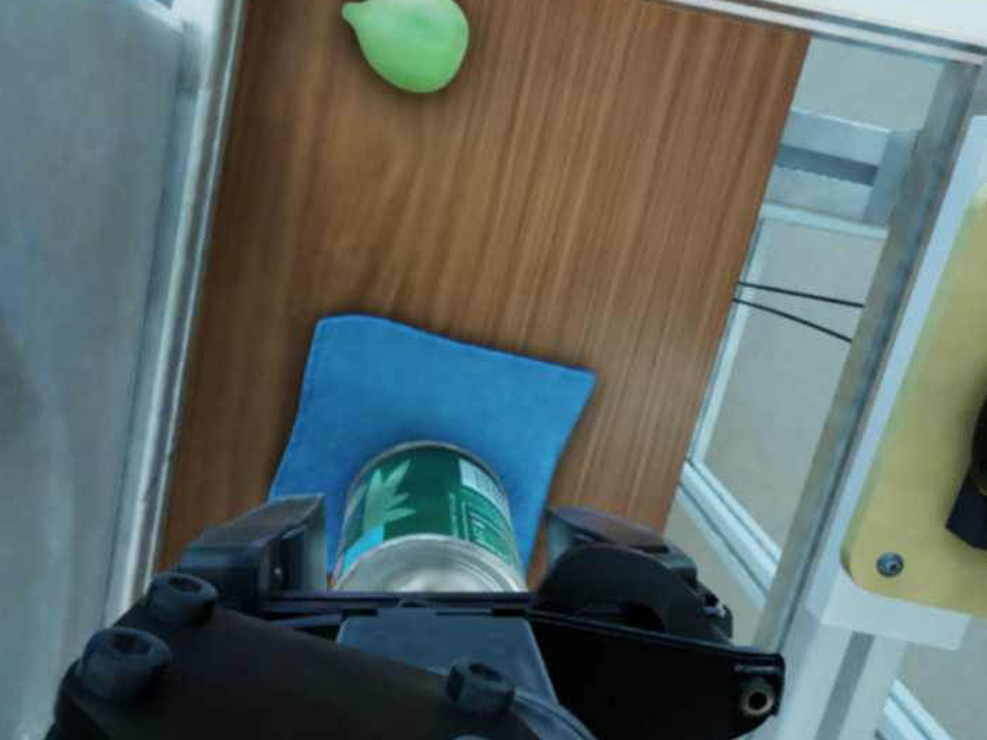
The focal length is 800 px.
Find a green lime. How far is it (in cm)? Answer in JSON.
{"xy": [419, 39], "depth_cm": 26.1}
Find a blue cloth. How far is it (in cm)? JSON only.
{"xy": [462, 384], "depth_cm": 31.0}
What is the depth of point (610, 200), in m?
0.302
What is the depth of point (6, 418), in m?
0.203
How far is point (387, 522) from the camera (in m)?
0.253
